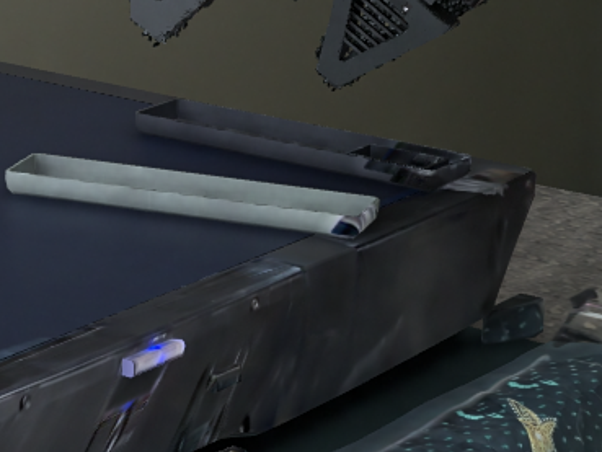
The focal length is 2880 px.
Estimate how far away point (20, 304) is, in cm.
138.2
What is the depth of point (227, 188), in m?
1.56
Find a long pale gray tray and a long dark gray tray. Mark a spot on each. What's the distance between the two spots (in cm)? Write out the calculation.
Long pale gray tray: at (323, 216), depth ≈ 149.8 cm
Long dark gray tray: at (413, 168), depth ≈ 158.8 cm
Difference across the image ≈ 6.3 cm
Depth difference = 158.8 - 149.8 = 9.0 cm
Straight-line distance = √(difference across the image² + depth difference²) = √(6.3² + 9.0²) = 11.0 cm
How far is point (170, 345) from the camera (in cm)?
135.2
